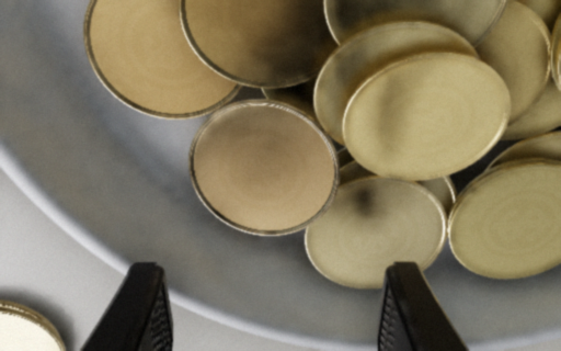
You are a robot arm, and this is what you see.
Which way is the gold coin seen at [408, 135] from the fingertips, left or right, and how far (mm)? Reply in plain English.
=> From here, 27 millimetres to the right.
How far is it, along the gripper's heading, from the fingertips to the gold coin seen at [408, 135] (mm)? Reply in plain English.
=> The gold coin seen at [408, 135]: 22 millimetres.
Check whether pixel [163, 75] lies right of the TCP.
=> no
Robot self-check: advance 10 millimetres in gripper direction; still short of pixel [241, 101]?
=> yes
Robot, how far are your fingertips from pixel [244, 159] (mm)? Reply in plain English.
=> 29 millimetres from the fingertips.
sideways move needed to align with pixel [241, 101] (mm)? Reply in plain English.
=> Should be 7 millimetres to the left.
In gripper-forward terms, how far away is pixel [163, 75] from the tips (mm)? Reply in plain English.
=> Approximately 28 millimetres.
